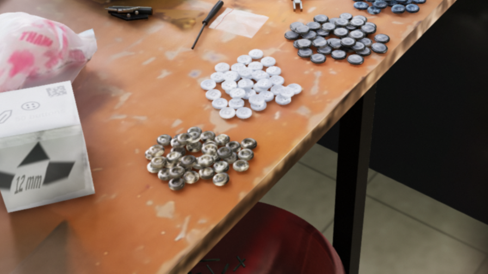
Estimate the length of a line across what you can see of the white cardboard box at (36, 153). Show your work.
Real size ~ 9.5 cm
Edges: (22, 89), (47, 204)
Size in pixels = sqrt((47 - 22)**2 + (204 - 89)**2) = 118 px
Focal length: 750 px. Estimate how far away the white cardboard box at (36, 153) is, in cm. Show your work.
Distance from the camera = focal length * real size / size in pixels = 750 * 9.5 / 118 = 60.4 cm
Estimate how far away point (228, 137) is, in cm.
64.3
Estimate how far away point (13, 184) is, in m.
0.579
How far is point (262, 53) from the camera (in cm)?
73.7
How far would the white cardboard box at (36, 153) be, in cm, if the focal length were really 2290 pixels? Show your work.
Distance from the camera = focal length * real size / size in pixels = 2290 * 9.5 / 118 = 184.4 cm
